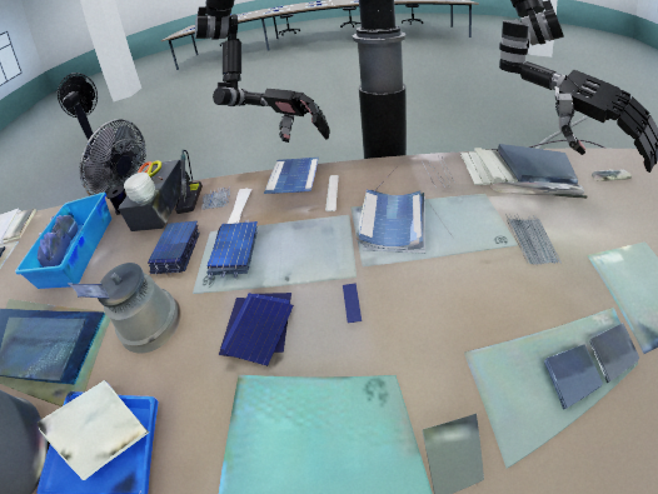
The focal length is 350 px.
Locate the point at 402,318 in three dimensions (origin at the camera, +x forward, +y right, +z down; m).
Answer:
(0.721, 0.153, 0.150)

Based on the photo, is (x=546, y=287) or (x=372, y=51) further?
(x=372, y=51)

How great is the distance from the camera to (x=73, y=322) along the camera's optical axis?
0.77 m

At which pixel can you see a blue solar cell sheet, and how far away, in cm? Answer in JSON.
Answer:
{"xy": [242, 236], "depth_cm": 91.0}

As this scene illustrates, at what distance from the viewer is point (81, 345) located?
0.72 m

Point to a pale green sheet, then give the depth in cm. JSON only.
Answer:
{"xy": [537, 403], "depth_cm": 53.2}

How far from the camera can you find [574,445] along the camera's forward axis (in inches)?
17.96

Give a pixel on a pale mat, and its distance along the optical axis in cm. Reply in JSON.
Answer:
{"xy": [475, 218], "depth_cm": 90.8}

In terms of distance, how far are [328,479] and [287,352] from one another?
27.4 centimetres

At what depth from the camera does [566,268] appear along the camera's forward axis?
74.2 cm

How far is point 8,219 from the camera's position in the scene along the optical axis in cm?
124.8

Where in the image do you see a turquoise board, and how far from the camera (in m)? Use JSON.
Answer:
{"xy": [280, 424], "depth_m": 0.581}

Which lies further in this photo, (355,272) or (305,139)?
(305,139)

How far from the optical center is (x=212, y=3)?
98.4 centimetres

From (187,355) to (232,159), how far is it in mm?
2443

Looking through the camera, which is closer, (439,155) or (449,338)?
(449,338)

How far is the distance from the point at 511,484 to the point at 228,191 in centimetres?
110.7

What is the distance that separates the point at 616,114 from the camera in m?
0.53

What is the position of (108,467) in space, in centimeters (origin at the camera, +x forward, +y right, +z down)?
(51.4, -44.0, 44.5)

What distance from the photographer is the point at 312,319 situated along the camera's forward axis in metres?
0.75

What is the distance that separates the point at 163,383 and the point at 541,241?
3.177ft

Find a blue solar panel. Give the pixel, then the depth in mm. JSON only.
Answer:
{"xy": [288, 174], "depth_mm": 1171}
